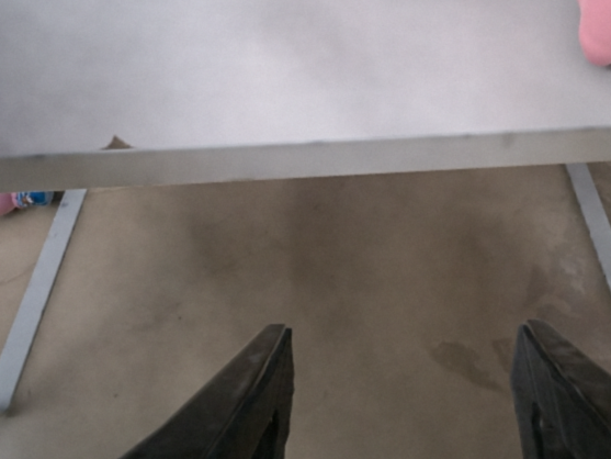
### From the camera's viewpoint, is the surface at column 97, row 418 closer in than the surface at column 430, row 79?
No.

### From the camera's viewpoint, is the surface at column 451, row 98 closer in than the surface at column 609, row 430?
No.

### Tell me the distance between the camera and the surface at column 496, row 9.
It's roughly 11.3 cm from the lens.

### I'd like the distance from the camera to the surface at column 516, row 66.
That's 10.2 cm.

### What is the depth value of the surface at column 29, row 181?
Looks like 11.1 cm.

### distance the surface at column 609, row 430 and the surface at column 496, row 9
Roughly 9.5 cm in a straight line.

